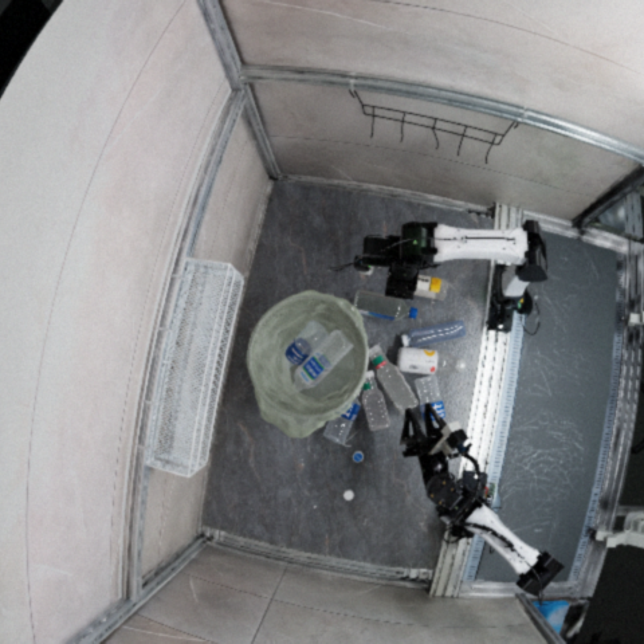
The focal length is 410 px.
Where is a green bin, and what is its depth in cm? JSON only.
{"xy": [270, 377], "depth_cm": 94.7}
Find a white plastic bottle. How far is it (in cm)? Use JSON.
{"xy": [428, 358], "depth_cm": 108.9}
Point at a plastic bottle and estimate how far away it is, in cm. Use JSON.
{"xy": [438, 285], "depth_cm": 113.0}
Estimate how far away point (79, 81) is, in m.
0.38
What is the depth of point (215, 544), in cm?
112.6
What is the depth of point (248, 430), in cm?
112.9
